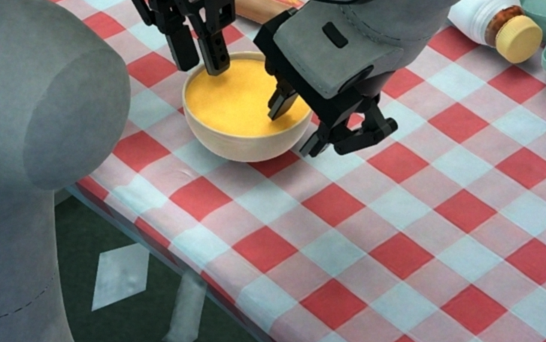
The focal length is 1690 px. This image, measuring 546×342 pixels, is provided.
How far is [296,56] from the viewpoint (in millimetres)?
1233

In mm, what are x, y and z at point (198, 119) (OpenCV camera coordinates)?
(-63, -44, 1443)

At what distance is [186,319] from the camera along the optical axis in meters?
1.39

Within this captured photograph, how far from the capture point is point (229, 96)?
4.820ft

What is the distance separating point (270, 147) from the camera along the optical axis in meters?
1.43

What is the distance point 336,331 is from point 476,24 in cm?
37.9

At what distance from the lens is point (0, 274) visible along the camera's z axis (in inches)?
43.91

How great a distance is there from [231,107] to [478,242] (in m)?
0.24

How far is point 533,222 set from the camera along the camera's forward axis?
1.43m

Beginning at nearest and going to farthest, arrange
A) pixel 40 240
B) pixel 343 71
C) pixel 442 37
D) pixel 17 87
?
1. pixel 17 87
2. pixel 40 240
3. pixel 343 71
4. pixel 442 37

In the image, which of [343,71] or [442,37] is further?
[442,37]

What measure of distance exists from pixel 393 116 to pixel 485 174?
107mm

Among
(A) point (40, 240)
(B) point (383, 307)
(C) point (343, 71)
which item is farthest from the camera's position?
(B) point (383, 307)

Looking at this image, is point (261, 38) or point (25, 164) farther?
point (261, 38)

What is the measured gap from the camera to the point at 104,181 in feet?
4.77

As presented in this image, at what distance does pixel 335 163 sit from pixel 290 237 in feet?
0.33

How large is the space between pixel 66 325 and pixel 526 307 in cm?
37.9

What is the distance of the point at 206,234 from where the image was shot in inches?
55.48

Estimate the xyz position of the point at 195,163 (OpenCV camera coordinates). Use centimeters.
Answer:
(-6.7, -0.7, 147.3)

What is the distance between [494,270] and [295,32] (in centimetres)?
29.2

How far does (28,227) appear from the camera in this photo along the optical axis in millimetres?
1102

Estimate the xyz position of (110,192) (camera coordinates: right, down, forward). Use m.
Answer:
(-0.139, 0.018, 1.444)
